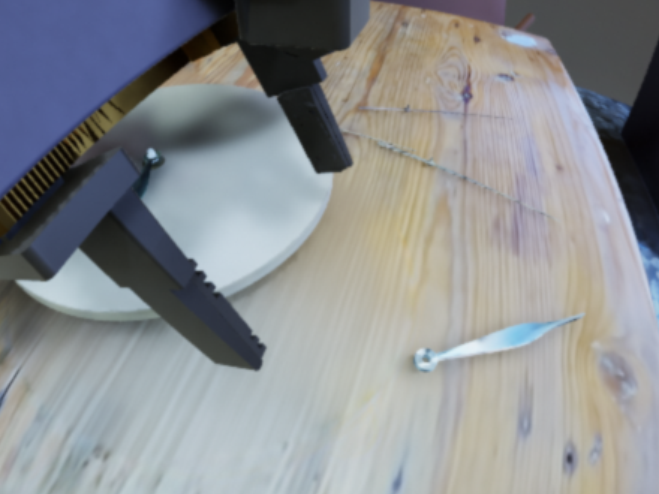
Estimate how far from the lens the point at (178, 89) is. 28.3 cm
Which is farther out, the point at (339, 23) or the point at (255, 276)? the point at (255, 276)
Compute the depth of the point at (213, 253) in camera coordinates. 17.8 cm
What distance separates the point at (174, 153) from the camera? 22.7 cm
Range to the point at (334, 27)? 7.1 cm
